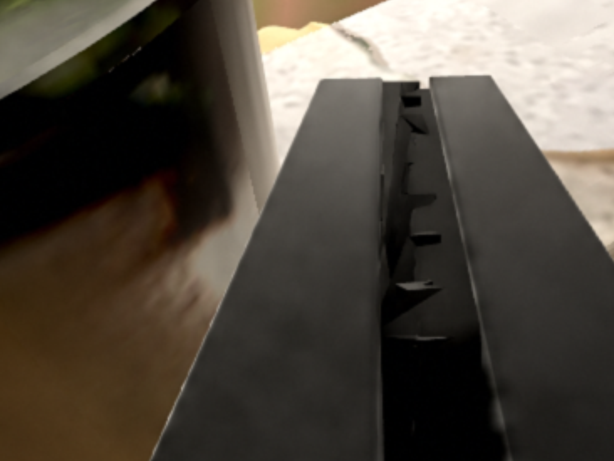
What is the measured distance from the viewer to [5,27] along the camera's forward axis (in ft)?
0.406

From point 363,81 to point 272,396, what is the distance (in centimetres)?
5.0

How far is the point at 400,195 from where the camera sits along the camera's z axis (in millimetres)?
52

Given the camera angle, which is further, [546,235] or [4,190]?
[4,190]

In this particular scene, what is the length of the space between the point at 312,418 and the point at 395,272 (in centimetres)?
1.3

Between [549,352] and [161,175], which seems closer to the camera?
[549,352]

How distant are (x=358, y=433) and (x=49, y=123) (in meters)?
0.054

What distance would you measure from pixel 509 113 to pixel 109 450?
68mm

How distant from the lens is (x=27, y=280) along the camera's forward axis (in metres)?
0.082

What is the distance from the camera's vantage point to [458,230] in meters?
0.046

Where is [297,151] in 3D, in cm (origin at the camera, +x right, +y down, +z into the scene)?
(-0.1, -0.6, 5.9)

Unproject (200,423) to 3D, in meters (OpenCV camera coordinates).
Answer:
(-0.004, 0.007, 0.031)

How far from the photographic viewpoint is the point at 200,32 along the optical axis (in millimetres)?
86

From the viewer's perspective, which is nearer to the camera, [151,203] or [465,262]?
[465,262]

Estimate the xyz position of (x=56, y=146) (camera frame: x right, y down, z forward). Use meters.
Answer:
(-0.023, -0.008, 0.076)

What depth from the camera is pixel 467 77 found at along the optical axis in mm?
76

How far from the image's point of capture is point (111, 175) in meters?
0.082

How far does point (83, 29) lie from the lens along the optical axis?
113 mm

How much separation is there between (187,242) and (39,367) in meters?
0.020

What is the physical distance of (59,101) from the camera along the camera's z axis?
7.1 centimetres
